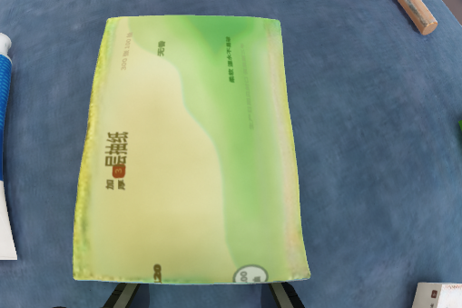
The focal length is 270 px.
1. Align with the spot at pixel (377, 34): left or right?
right
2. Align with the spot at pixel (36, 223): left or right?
left
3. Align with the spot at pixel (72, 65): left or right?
left
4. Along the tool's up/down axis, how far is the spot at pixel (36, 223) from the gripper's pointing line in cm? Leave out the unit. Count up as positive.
+1.8
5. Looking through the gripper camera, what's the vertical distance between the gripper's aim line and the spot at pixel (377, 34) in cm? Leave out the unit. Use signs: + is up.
+18.8
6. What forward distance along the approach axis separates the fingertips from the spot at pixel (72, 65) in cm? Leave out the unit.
7.8
